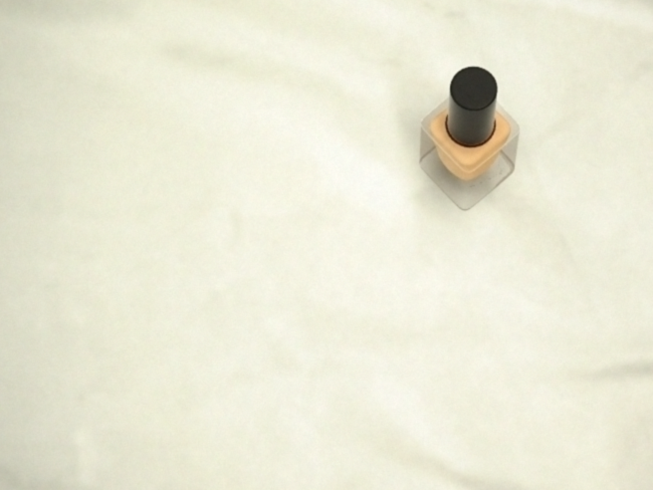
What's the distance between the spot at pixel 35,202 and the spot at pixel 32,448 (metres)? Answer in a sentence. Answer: distance from the spot at pixel 35,202 to the spot at pixel 32,448 is roughly 0.09 metres
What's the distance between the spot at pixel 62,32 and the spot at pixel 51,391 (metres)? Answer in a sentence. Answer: distance from the spot at pixel 62,32 to the spot at pixel 51,391 is roughly 0.14 metres
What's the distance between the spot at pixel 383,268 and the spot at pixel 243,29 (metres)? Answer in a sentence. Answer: distance from the spot at pixel 383,268 to the spot at pixel 243,29 is roughly 0.11 metres
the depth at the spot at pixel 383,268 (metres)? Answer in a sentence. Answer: The distance from the camera to the spot at pixel 383,268 is 1.31 metres.
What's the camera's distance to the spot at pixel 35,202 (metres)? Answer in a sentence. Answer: Relative to the camera, the spot at pixel 35,202 sits at a depth of 1.31 metres.
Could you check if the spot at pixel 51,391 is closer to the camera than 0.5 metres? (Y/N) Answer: N
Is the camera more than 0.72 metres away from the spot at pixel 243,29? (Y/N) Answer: Y
